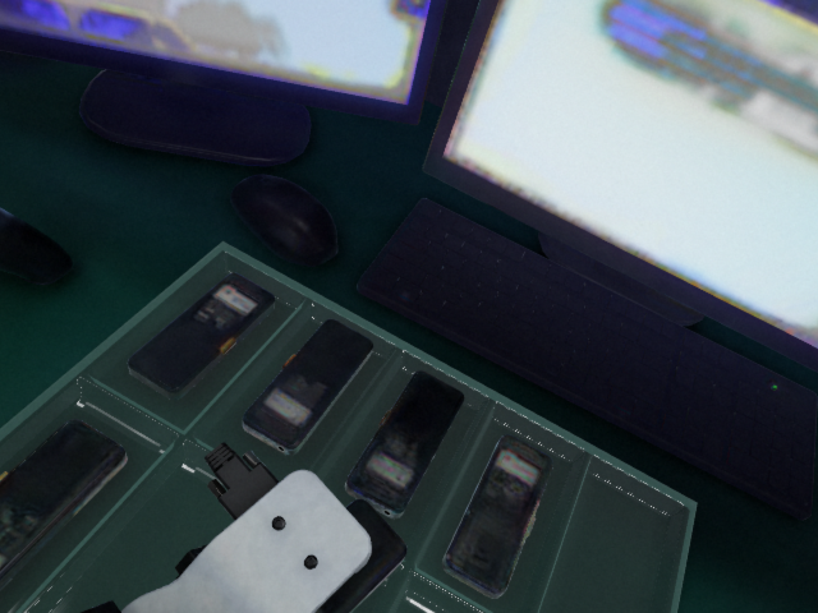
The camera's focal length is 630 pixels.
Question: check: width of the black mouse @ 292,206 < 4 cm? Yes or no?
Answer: No

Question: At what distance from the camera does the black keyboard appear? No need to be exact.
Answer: 59 cm

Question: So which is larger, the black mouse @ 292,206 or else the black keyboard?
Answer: The black keyboard

